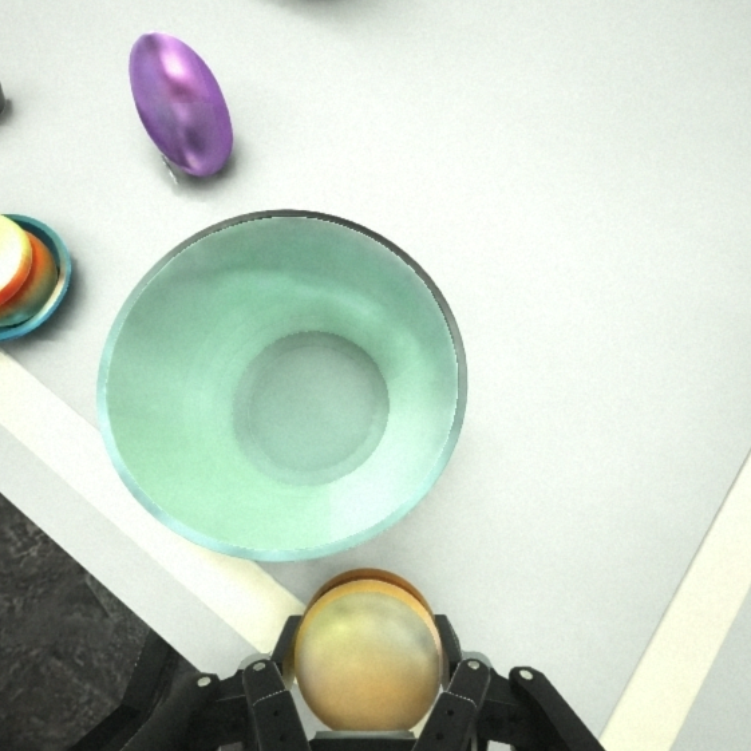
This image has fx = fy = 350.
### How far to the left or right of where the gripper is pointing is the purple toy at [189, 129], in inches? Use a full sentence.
Measured sideways from the fingers, the position of the purple toy at [189, 129] is 4.7 inches left.

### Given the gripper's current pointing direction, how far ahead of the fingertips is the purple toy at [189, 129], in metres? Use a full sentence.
The along-axis distance from the fingertips to the purple toy at [189, 129] works out to 0.042 metres.

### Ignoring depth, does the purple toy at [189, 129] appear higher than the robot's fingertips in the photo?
Yes.

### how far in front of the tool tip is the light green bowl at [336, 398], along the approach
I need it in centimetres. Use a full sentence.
The along-axis distance from the fingertips to the light green bowl at [336, 398] works out to 4.8 centimetres.

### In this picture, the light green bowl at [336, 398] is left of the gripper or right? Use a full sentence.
To grasp the light green bowl at [336, 398], the jaws have to slide left.

